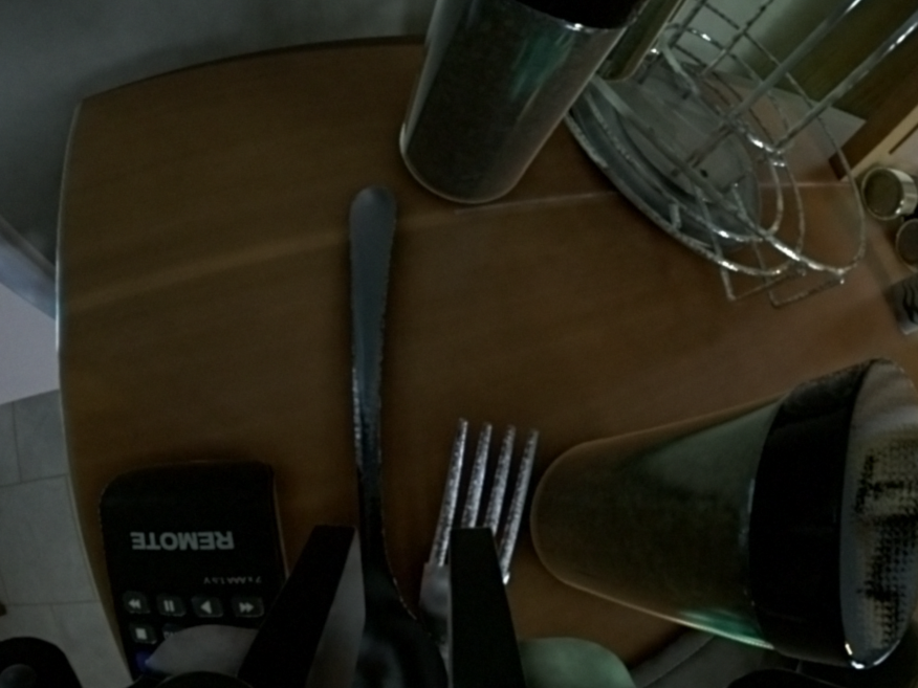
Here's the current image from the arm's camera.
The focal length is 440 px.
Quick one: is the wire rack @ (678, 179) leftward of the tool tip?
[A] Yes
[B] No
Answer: [B]
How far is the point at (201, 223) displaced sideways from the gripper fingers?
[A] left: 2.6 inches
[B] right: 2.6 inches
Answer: [A]
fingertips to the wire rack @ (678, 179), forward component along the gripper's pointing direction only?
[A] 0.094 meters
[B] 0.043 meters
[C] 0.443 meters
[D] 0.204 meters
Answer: [A]
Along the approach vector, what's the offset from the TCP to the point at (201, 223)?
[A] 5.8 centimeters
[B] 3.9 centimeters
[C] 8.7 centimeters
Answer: [A]
